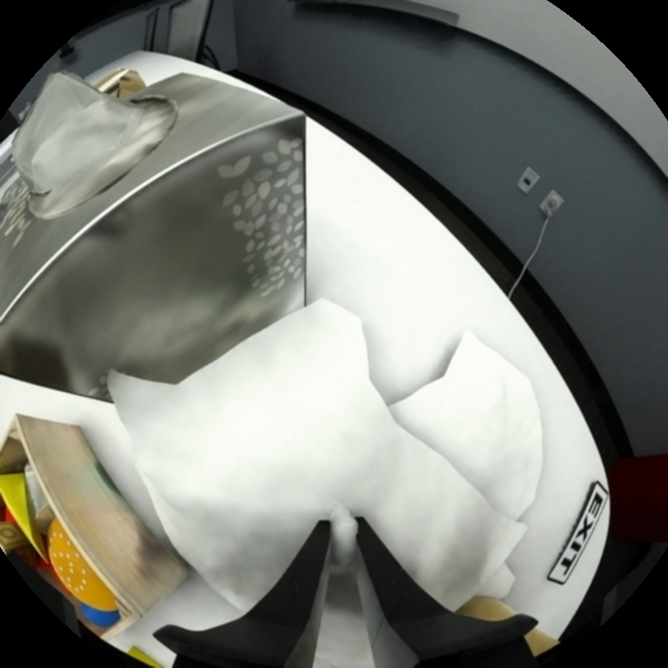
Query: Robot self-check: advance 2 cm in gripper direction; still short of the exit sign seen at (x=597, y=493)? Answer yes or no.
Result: yes
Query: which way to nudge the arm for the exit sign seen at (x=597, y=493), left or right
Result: right
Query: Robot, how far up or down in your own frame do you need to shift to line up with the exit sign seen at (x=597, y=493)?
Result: down 7.2 cm
